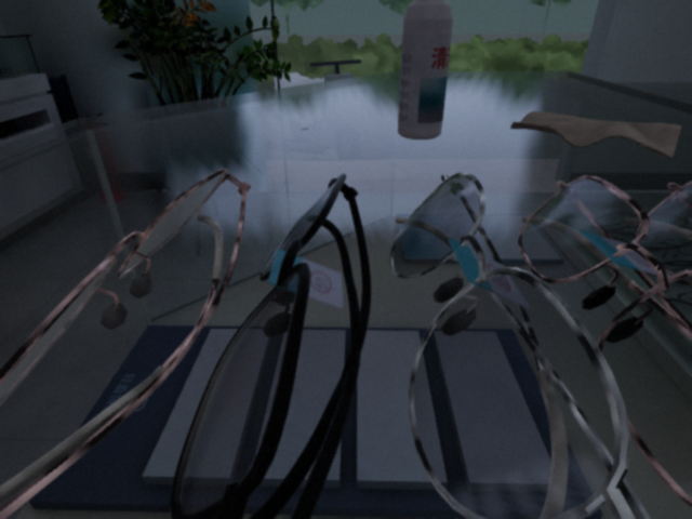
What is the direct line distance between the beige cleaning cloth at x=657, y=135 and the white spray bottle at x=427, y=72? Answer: Just about 0.152m.
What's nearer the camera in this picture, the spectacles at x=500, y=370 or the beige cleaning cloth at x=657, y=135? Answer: Going with the spectacles.
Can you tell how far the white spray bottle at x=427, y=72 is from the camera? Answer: Roughly 0.258m.
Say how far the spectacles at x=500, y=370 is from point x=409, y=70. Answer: Estimated: 0.232m.
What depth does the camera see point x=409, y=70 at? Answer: Its depth is about 0.262m.
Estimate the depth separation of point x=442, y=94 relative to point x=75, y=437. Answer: About 0.192m.
